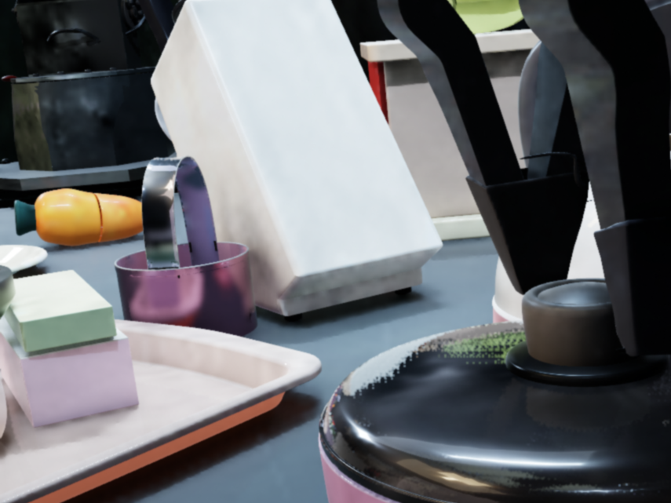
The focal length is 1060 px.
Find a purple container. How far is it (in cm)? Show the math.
Location: (202, 271)
Opposite edges: (123, 256), (236, 242)
Size in pixels = √((236 − 123)² + (256 − 242)²) = 114 px
Real size ≈ 4.8 cm
Distance = focal length × real size ÷ size in pixels = 1060 × 4.8 ÷ 114 = 44.6 cm
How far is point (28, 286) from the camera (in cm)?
38.0
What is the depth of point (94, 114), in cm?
85.8
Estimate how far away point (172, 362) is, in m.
0.40
